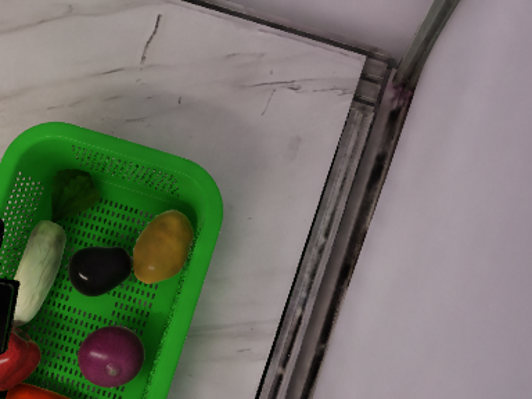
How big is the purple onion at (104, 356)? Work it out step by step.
Real size ≈ 7.6 cm
Opposite edges: (77, 356), (145, 356)
Size in pixels = 145 − 77 = 68 px
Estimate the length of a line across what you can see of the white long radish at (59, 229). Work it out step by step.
Real size ≈ 20.2 cm
Opposite edges: (22, 325), (83, 170)
Size in pixels = √((83 − 22)² + (325 − 170)²) = 167 px
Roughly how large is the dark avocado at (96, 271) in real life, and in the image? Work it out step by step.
Real size ≈ 7.4 cm
Opposite edges: (67, 271), (131, 271)
Size in pixels = 131 − 67 = 64 px
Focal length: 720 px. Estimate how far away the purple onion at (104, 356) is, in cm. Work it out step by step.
Distance = focal length × real size ÷ size in pixels = 720 × 7.6 ÷ 68 = 80.5 cm
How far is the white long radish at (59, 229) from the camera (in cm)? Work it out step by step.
Distance = focal length × real size ÷ size in pixels = 720 × 20.2 ÷ 167 = 87.1 cm
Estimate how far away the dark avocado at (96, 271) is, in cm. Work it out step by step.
Distance = focal length × real size ÷ size in pixels = 720 × 7.4 ÷ 64 = 83.2 cm
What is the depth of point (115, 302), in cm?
88.9
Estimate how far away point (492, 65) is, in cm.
43.4
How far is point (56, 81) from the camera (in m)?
0.940
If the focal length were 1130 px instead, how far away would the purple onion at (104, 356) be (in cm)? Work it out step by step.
Distance = focal length × real size ÷ size in pixels = 1130 × 7.6 ÷ 68 = 126.3 cm
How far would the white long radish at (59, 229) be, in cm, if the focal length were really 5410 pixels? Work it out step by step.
Distance = focal length × real size ÷ size in pixels = 5410 × 20.2 ÷ 167 = 654.4 cm
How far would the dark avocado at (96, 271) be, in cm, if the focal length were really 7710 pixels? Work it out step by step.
Distance = focal length × real size ÷ size in pixels = 7710 × 7.4 ÷ 64 = 891.5 cm
